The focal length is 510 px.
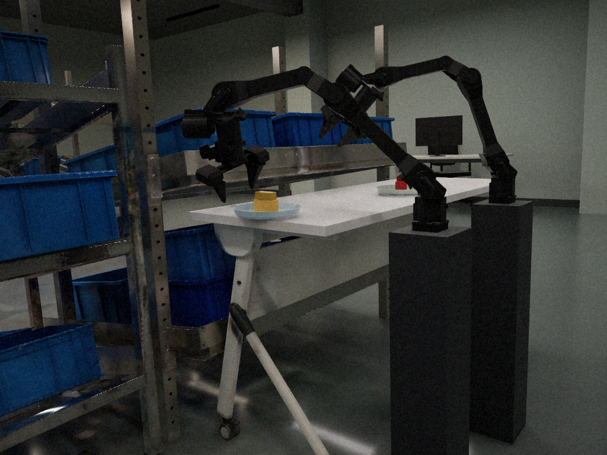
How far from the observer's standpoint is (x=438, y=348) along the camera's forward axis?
113.0 centimetres

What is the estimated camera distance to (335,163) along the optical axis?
2064 mm

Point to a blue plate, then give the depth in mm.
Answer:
(284,212), 1302 mm

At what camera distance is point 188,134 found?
1185mm

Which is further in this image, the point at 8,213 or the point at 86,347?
the point at 86,347

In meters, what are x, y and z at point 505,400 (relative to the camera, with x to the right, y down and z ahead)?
(0.621, 0.530, 1.576)

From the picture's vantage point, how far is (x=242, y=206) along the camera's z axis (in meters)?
1.425

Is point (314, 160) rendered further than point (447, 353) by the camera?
Yes

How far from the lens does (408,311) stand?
3.817ft

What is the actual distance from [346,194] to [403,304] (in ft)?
2.418

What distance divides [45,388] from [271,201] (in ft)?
2.663

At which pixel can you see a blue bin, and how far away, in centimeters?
(31, 202), 113.5 centimeters

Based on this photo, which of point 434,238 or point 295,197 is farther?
point 295,197

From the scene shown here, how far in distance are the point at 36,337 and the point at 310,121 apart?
121.7 centimetres

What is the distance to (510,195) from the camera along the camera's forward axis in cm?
152.9

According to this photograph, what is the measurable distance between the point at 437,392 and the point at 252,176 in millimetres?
670

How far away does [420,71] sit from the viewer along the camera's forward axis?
1.505m

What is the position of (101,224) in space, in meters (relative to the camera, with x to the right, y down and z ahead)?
(-0.497, -0.007, 1.262)

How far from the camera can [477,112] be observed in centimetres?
150.9
